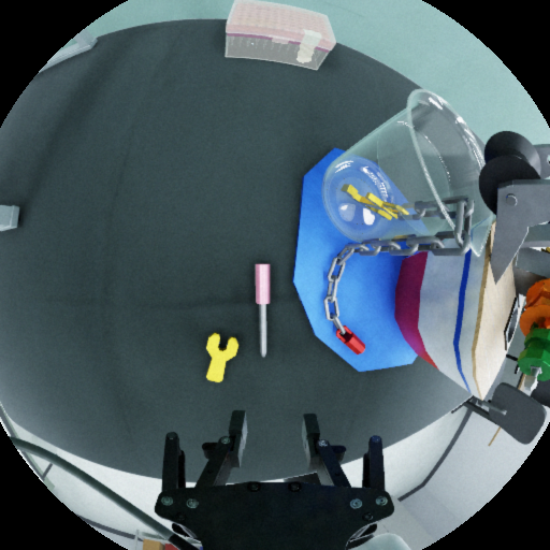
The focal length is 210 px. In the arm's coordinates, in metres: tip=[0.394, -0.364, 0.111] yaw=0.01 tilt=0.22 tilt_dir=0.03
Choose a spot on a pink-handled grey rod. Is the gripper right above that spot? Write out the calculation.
Pink-handled grey rod: at (262, 302)
Where the gripper would land: (255, 367)
Offset right in the picture ≈ 0.005 m
Offset up in the picture ≈ 0.064 m
Picture right, in the arm's axes = (cos(yaw), sin(yaw)) = (cos(0.01), sin(0.01)) = (1.000, 0.010)
Picture up, in the arm's axes = (-sin(yaw), cos(yaw)) = (-0.010, 1.000)
Move = offset right × picture right + offset up × picture up = 0.005 × (1.000, 0.010) + 0.064 × (-0.010, 1.000) = (0.004, 0.064) m
Goal = tip + move = (0.394, -0.364) + (0.004, 0.064) = (0.398, -0.300) m
Length of the move = √(0.004² + 0.064²) = 0.064 m
Lined up (within 0.02 m)? 0.064 ≥ 0.02, so no
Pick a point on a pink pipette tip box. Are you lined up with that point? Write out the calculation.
Pink pipette tip box: at (281, 38)
Where the gripper would land: (255, 367)
Offset right in the picture ≈ 0.015 m
Offset up in the picture ≈ 0.327 m
Picture right, in the arm's axes = (cos(yaw), sin(yaw)) = (cos(0.01), sin(0.01)) = (1.000, 0.010)
Picture up, in the arm's axes = (-sin(yaw), cos(yaw)) = (-0.010, 1.000)
Move = offset right × picture right + offset up × picture up = 0.015 × (1.000, 0.010) + 0.327 × (-0.010, 1.000) = (0.012, 0.327) m
Goal = tip + move = (0.394, -0.364) + (0.012, 0.327) = (0.406, -0.037) m
Length of the move = √(0.012² + 0.327²) = 0.327 m
Lined up (within 0.02 m)? 0.327 ≥ 0.02, so no
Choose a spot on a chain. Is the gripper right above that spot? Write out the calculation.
Chain: at (350, 343)
Where the gripper would land: (255, 367)
Offset right in the picture ≈ 0.084 m
Offset up in the picture ≈ 0.022 m
Picture right, in the arm's axes = (cos(yaw), sin(yaw)) = (cos(0.01), sin(0.01)) = (1.000, 0.010)
Picture up, in the arm's axes = (-sin(yaw), cos(yaw)) = (-0.010, 1.000)
Move = offset right × picture right + offset up × picture up = 0.084 × (1.000, 0.010) + 0.022 × (-0.010, 1.000) = (0.084, 0.023) m
Goal = tip + move = (0.394, -0.364) + (0.084, 0.023) = (0.478, -0.341) m
Length of the move = √(0.084² + 0.023²) = 0.087 m
Lined up (within 0.02 m)? 0.087 ≥ 0.02, so no
